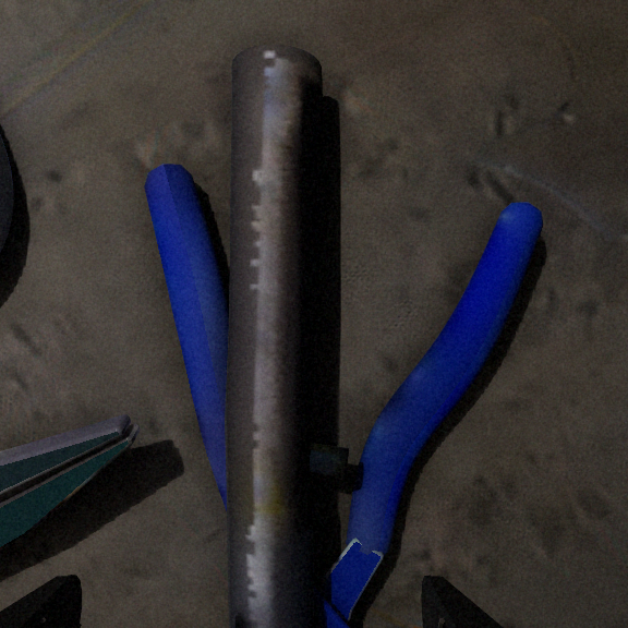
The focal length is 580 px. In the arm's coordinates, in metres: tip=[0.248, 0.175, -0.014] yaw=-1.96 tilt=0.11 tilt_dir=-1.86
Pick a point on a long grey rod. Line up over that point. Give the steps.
Long grey rod: at (266, 566)
Going straight down, the gripper lands at: (249, 461)
Error right in the picture: about 0.004 m
Error up in the picture: about -0.019 m
Picture right, in the arm's axes = (cos(yaw), sin(yaw)) = (cos(-1.96), sin(-1.96)) = (-0.379, -0.925)
Picture up, in the arm's axes = (-sin(yaw), cos(yaw)) = (0.925, -0.379)
Move = error right * picture right + error up * picture up = 0.004 * (-0.379, -0.925) + (-0.019) * (0.925, -0.379) = (-0.019, 0.004) m
Target = tip + move = (0.248, 0.175) + (-0.019, 0.004) = (0.229, 0.179) m
Length of the move = sqrt((-0.019)^2 + 0.004^2) = 0.019 m
Already lined up (within 0.02 m)? 0.019 < 0.02, so yes
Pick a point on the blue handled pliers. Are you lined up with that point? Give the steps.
Blue handled pliers: at (511, 250)
Going straight down, the gripper lands at: (249, 461)
Error right in the picture: about 0.055 m
Error up in the picture: about 0.040 m
Picture right, in the arm's axes = (cos(yaw), sin(yaw)) = (cos(-1.96), sin(-1.96)) = (-0.379, -0.925)
Picture up, in the arm's axes = (-sin(yaw), cos(yaw)) = (0.925, -0.379)
Move = error right * picture right + error up * picture up = 0.055 * (-0.379, -0.925) + 0.040 * (0.925, -0.379) = (0.016, -0.066) m
Target = tip + move = (0.248, 0.175) + (0.016, -0.066) = (0.264, 0.109) m
Length of the move = sqrt(0.016^2 + (-0.066)^2) = 0.068 m
Lined up (within 0.02 m)? 0.068 >= 0.02, so no
